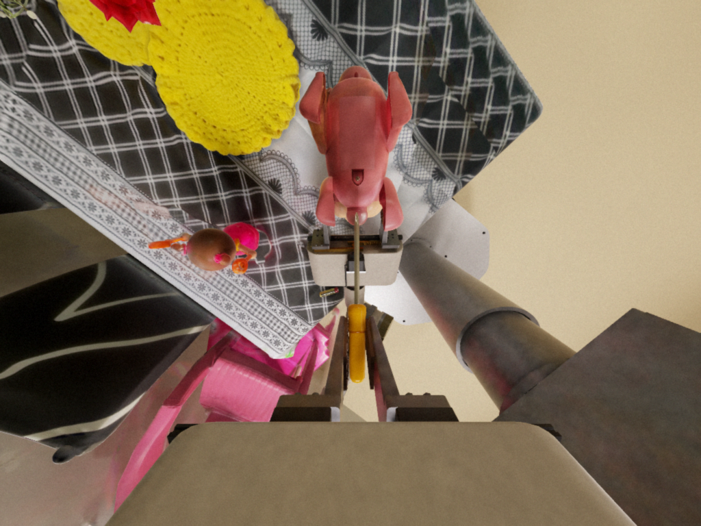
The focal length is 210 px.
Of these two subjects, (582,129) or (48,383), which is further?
(582,129)

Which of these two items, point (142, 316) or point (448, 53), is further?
point (142, 316)

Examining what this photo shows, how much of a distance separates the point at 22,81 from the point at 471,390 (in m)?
2.388

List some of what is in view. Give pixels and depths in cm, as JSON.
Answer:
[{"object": "pink animal toy", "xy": [376, 191], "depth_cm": 20.8}, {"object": "pink dress doll toy", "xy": [222, 246], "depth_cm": 37.4}, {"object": "yellow handled screwdriver", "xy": [357, 342], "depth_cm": 16.7}]

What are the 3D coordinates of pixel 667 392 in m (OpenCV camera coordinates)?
(0.257, 0.104, 0.173)

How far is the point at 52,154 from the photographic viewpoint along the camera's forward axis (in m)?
0.463

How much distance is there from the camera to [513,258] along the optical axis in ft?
4.342

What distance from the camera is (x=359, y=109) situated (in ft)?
0.577

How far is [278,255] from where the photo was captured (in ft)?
1.738

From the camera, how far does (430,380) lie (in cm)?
160.0

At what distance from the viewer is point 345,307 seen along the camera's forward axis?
142.2 centimetres

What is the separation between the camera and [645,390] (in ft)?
0.598

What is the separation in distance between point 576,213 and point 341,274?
1625 millimetres

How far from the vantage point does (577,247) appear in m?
1.304

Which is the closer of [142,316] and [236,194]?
[236,194]

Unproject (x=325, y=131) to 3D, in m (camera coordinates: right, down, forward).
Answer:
(-0.022, -0.116, 0.189)

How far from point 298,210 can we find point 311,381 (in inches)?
58.86

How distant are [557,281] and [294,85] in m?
1.781
